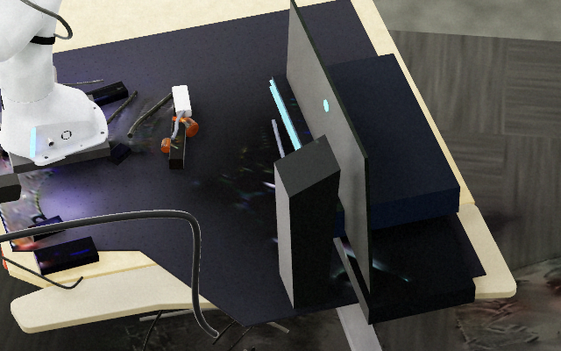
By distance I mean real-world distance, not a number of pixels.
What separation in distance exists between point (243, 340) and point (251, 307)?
3.039ft

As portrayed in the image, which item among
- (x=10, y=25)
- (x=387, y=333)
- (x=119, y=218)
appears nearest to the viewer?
(x=119, y=218)

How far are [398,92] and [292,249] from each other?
1.839 feet

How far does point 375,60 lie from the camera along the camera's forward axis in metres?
4.467

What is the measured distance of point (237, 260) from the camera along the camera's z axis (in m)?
4.210

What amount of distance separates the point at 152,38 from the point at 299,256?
2.963ft

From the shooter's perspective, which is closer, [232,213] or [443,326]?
[232,213]

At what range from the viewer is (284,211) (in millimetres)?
3967

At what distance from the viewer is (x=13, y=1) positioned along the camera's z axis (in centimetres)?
405.7

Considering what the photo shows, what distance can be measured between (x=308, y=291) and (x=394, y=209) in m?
0.253

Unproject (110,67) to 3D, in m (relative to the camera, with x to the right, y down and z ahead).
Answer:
(-0.376, -0.240, 4.639)

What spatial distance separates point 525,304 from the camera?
5112mm

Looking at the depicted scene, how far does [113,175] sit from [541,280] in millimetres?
1291

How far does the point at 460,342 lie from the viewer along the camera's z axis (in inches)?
197.80

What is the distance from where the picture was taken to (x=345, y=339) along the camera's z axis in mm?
5034

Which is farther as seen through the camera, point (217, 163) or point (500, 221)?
point (500, 221)

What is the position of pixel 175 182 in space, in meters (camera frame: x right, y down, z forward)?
(-0.219, 0.016, 4.372)

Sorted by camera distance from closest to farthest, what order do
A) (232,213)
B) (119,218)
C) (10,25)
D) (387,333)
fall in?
1. (119,218)
2. (10,25)
3. (232,213)
4. (387,333)

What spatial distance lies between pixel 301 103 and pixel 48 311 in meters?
0.684

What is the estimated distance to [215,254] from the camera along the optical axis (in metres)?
4.221

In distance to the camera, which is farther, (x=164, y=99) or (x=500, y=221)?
(x=500, y=221)

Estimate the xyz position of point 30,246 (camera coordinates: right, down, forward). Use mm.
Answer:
(-507, 143, 4241)

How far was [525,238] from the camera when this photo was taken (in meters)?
5.276
